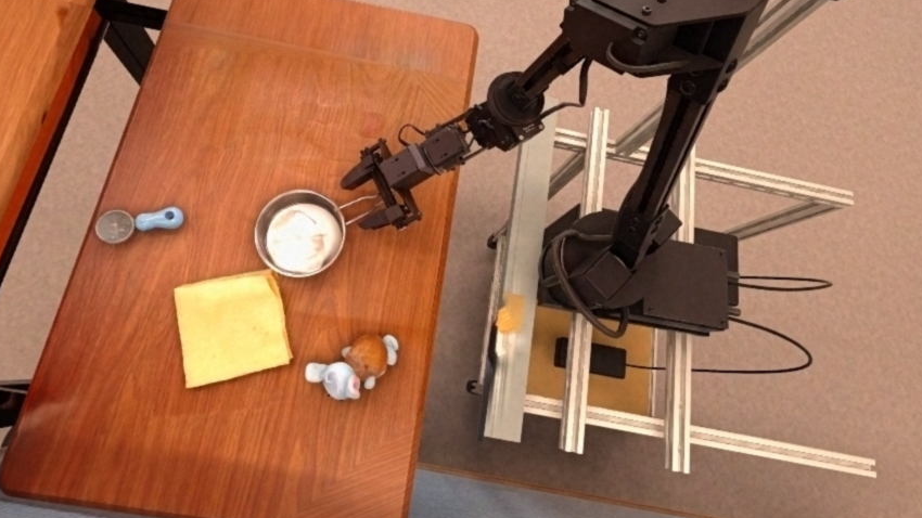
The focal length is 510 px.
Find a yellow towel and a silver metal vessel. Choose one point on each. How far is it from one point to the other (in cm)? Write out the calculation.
Yellow towel: pixel (243, 337), depth ≈ 53.4 cm
Silver metal vessel: pixel (287, 231), depth ≈ 57.8 cm
Difference in the image plane ≈ 11.6 cm
Depth difference = 57.8 - 53.4 = 4.4 cm
Straight-line distance = √(difference in the image plane² + depth difference²) = √(11.6² + 4.4²) = 12.4 cm
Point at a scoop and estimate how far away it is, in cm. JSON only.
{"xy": [106, 230], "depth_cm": 54.8}
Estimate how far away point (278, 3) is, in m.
0.67
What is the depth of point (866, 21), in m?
1.66
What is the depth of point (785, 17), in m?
0.41
